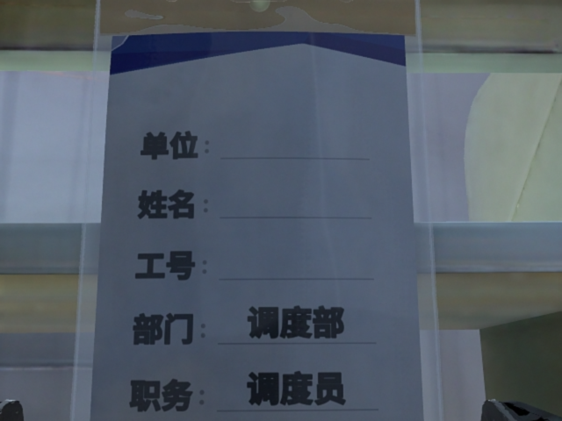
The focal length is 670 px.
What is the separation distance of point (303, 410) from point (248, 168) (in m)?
0.051

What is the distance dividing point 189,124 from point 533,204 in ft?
0.579

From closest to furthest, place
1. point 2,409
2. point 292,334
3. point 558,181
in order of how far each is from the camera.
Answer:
point 2,409 → point 292,334 → point 558,181

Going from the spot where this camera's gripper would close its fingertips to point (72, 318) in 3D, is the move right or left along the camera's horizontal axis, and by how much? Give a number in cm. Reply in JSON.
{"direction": "left", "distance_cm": 7.6}

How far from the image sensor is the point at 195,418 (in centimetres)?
13.1

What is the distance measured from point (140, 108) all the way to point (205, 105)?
14 millimetres

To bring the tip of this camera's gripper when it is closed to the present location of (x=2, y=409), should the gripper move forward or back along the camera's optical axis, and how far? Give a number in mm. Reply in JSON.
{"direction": "back", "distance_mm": 21}

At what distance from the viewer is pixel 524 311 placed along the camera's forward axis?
245 mm

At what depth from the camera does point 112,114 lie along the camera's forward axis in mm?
146

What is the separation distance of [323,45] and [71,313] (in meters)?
0.142

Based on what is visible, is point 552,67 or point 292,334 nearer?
point 292,334

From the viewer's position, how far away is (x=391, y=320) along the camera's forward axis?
0.448 ft

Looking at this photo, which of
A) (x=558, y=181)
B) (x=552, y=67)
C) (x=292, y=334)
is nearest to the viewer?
(x=292, y=334)

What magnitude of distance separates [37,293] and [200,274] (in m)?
0.066

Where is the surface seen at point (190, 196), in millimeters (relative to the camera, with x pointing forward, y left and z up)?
(141, 19, 3)

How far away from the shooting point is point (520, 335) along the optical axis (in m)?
0.286

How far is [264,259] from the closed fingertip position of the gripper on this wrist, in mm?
24

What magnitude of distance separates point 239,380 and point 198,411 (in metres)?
0.010

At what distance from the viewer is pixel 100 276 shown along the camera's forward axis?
138 mm

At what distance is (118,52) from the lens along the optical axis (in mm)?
150

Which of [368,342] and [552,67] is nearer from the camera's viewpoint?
[368,342]

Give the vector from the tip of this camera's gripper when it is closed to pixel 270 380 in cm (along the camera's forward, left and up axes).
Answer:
(-0.3, -0.3, 0.0)

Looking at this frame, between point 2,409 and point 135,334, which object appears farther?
point 135,334

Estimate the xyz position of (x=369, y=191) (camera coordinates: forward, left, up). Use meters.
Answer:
(0.142, -0.019, 0.004)

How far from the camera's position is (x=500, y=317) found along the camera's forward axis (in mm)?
266

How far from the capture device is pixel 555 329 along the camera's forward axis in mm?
251

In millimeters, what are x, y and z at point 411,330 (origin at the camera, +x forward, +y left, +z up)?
(137, -27, -25)
